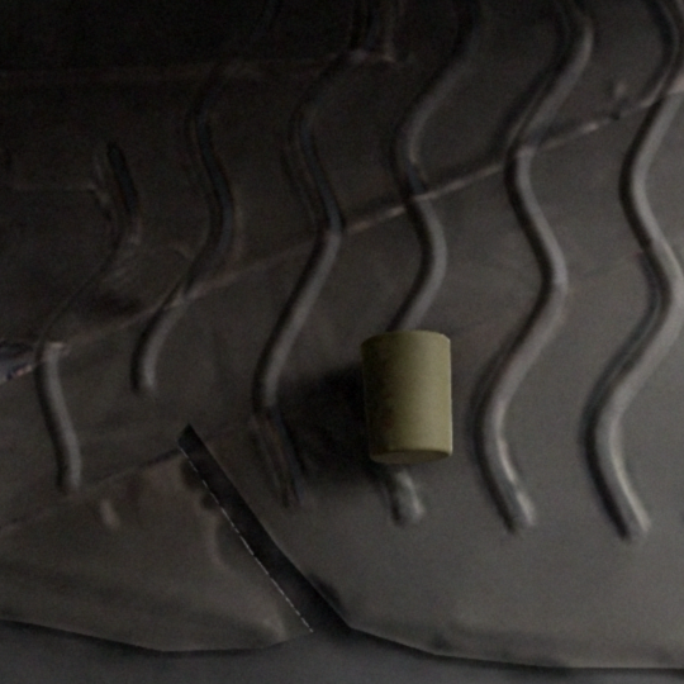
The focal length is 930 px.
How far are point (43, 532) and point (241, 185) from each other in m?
0.067

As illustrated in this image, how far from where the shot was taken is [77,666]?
0.143m

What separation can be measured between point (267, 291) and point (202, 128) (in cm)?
3.3

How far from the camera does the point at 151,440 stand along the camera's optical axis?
0.495ft

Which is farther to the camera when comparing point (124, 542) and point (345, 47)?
point (345, 47)

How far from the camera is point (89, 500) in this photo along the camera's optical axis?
148mm

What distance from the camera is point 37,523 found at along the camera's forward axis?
14.8 centimetres

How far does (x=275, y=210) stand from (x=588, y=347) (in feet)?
0.186

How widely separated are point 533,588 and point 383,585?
0.023m

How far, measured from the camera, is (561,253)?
0.156m

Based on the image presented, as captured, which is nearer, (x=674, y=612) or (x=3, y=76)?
(x=674, y=612)

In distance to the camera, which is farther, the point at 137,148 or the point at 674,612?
the point at 137,148

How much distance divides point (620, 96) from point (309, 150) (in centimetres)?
5.4

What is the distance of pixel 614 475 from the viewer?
5.69 inches

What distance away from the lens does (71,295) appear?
0.521 ft

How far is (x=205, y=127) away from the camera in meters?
0.166

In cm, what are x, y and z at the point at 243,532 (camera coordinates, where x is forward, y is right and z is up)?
(14.8, -1.6, -3.1)

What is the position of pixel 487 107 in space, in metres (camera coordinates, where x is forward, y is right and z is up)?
(0.164, 0.025, 0.040)

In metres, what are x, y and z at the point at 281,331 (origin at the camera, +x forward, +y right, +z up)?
(0.154, -0.010, 0.002)

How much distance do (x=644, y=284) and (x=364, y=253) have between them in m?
0.046

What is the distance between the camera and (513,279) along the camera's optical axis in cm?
15.5
